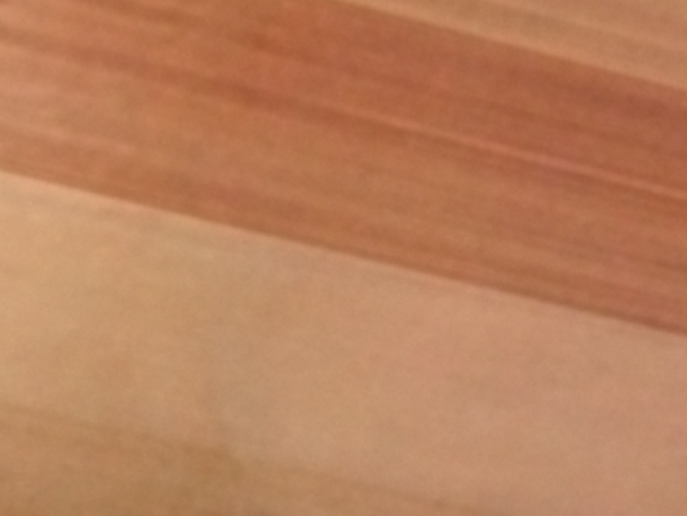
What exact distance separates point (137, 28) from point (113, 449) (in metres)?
0.054

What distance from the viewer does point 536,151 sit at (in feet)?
0.722

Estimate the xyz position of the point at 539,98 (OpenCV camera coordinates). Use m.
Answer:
(0.024, -0.019, 0.218)

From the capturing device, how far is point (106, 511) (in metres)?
0.230

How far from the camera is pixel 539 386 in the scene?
0.229 meters

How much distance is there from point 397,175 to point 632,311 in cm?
3.5

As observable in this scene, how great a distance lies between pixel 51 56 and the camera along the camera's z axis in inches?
8.34

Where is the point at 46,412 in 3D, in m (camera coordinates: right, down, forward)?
(-0.037, 0.019, 0.225)

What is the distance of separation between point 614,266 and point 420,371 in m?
0.028

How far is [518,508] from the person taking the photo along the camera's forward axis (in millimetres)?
234

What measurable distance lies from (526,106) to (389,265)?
2.6 cm

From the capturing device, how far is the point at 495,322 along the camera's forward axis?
0.742 ft

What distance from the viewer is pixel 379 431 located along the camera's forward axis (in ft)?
0.752

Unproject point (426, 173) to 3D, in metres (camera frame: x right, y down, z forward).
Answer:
(0.010, -0.010, 0.220)

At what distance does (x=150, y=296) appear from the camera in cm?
22.2

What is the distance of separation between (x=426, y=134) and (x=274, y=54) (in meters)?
0.021

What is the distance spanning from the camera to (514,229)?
223 millimetres
